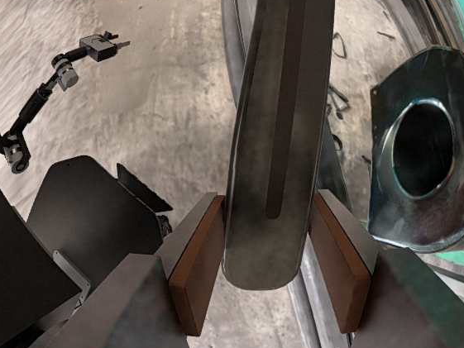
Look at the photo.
Could you work out how far sideways the hand has to go to line up with the large dark grey tube near (415, 202)?

right: 107 mm

What distance along the pointing axis separates the jaws from the large dark grey tube near (415, 202)?

64 mm

